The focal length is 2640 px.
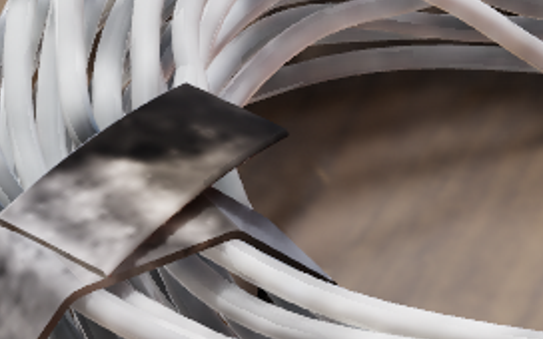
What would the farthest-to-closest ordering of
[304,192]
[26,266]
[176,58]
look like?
[304,192]
[176,58]
[26,266]

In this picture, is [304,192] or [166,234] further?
[304,192]

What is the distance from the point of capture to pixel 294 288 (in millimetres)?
338

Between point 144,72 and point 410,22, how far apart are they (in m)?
0.08

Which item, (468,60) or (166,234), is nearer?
(166,234)

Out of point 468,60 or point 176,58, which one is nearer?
point 176,58

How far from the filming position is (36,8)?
40.3 cm

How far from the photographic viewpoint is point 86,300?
0.33 meters

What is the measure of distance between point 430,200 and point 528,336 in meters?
0.09

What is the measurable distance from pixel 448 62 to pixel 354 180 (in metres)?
0.03

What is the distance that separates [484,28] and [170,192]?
0.10m

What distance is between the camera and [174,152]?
13.72 inches

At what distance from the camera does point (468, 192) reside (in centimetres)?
43.2

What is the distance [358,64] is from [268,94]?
0.055ft

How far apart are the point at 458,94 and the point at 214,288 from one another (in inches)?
4.60

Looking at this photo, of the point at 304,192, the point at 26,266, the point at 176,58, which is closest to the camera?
the point at 26,266

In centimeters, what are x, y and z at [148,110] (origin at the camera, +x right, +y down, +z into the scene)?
(-1.7, -0.8, 35.6)

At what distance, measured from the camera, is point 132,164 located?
1.133 feet

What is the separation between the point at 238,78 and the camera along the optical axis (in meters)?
0.42

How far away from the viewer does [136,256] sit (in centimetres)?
33.5

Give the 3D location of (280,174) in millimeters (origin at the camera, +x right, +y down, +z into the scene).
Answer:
(1, 1, 433)

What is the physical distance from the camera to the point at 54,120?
14.94 inches

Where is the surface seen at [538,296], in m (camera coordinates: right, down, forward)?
(0.042, 0.020, 0.413)
